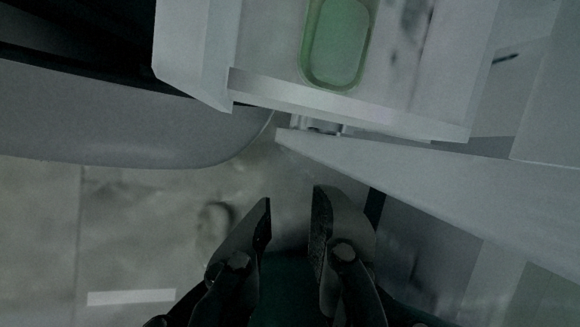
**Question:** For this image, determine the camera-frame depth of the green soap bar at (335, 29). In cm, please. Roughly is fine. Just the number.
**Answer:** 21

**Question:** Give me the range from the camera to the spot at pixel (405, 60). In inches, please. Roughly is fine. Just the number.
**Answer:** 10

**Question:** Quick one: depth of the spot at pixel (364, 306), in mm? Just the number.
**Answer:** 61

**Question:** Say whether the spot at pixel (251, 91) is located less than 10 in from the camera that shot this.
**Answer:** yes

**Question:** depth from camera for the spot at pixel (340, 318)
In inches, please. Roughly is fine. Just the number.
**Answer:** 3

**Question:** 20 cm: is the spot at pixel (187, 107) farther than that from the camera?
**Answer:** yes

